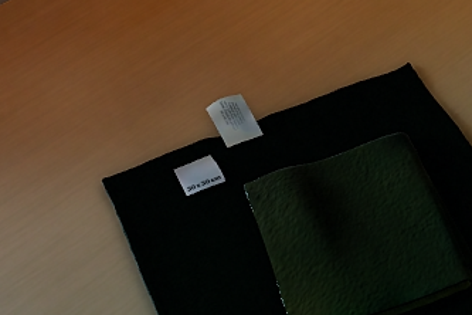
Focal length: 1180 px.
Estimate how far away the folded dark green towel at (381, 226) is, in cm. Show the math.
True size ≈ 15.4 cm
Edges: (273, 269), (443, 202)
Size in pixels = √((443 − 273)² + (269 − 202)²) = 183 px
Depth = focal length × true size ÷ size in pixels = 1180 × 15.4 ÷ 183 = 99.3 cm
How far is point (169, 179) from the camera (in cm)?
103.3
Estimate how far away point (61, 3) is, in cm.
118.6
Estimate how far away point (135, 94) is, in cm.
110.5
